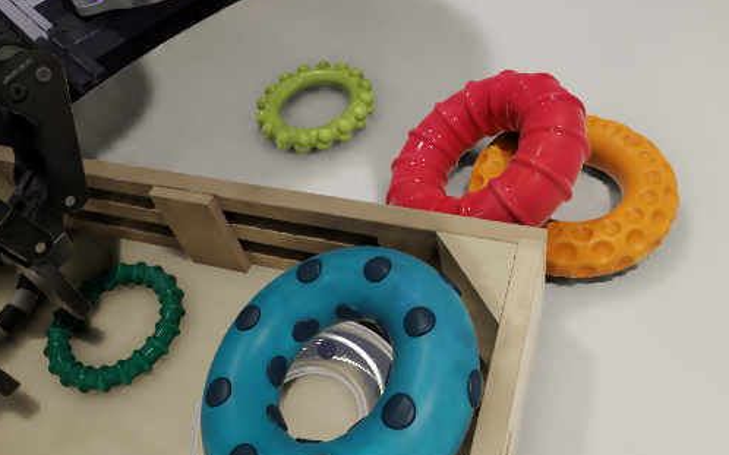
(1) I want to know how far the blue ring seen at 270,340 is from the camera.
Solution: 8.6 inches
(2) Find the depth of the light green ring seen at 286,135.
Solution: 13.2 inches
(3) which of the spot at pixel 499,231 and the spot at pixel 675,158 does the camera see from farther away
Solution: the spot at pixel 675,158
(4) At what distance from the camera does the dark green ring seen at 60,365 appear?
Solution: 10.7 inches
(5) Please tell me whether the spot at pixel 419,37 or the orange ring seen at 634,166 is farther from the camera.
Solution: the spot at pixel 419,37
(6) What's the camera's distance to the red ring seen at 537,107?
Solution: 9.9 inches
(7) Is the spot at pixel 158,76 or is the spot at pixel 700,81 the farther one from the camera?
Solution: the spot at pixel 158,76
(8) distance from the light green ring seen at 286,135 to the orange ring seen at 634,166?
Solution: 6.8 inches
